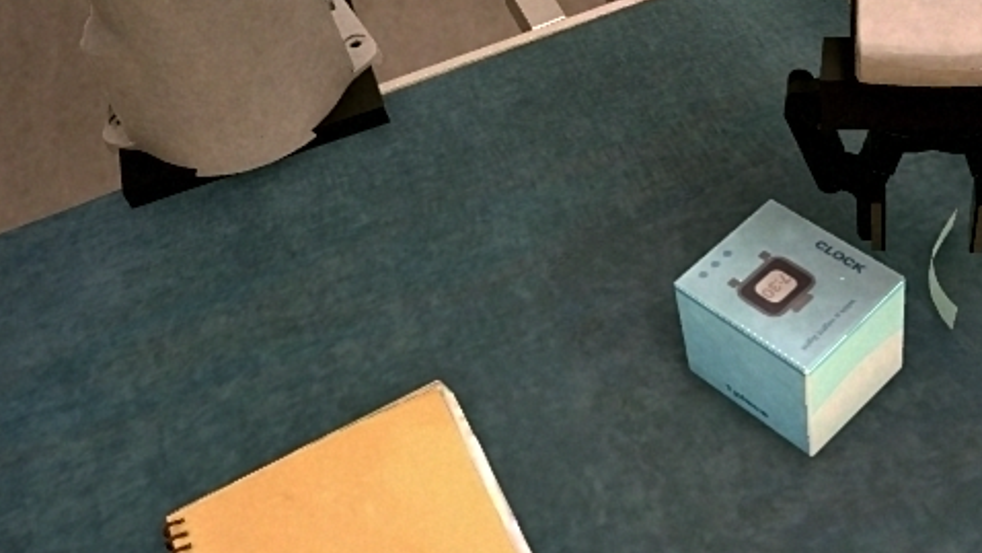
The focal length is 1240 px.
gripper opening for the light blue box @ [802, 371] = 4.3 in
the light blue box @ [802, 371] depth (from camera) = 21.3 in
